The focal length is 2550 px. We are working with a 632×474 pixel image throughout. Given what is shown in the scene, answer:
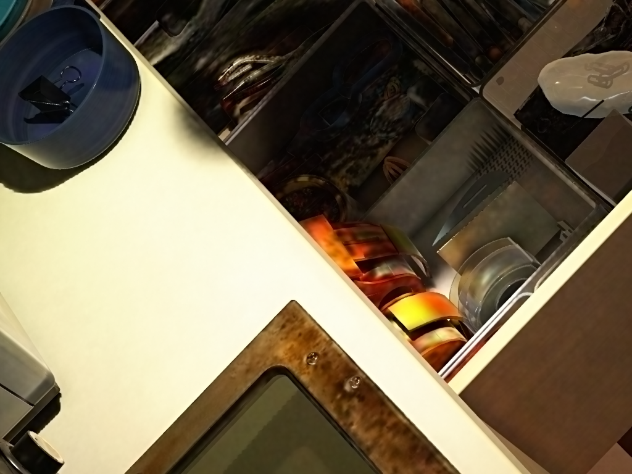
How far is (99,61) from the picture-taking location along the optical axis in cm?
176.6

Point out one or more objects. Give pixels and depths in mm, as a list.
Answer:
- scissors (310,130): 1884 mm

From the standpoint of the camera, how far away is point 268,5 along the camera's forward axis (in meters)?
1.95

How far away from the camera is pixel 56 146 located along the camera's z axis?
1.70 meters

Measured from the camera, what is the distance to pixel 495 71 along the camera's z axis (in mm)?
1765

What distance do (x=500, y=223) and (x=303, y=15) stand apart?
0.31 meters

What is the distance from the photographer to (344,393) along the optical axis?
4.695ft

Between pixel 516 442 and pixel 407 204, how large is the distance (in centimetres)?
24.5

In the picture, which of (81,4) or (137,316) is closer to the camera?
(137,316)

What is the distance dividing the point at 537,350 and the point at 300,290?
15.1 cm

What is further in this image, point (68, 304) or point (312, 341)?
point (68, 304)

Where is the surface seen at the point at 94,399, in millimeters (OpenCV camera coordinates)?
(-141, 104, 1629)

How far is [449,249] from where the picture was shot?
5.547ft

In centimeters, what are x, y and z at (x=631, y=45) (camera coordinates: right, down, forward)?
(21.6, -13.1, 174.3)

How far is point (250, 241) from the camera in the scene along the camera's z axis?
5.297 feet

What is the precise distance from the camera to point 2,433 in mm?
1623

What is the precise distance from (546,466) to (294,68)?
40.0 cm

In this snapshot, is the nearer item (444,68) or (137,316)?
(137,316)
